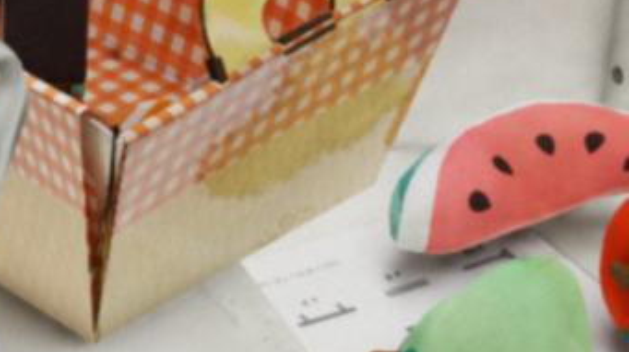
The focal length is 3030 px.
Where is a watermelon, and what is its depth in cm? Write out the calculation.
Location: (449, 188)
Endpoints: (488, 115), (527, 226)
Span in the image = sqrt((527 - 488)**2 + (226 - 115)**2) = 118 px
Real span ~ 5.0 cm
Depth = focal length * real span / span in the image = 3030 * 5.0 / 118 = 128.4 cm
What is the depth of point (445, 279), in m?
1.284
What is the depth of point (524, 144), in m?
1.282
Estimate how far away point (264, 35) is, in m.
0.938
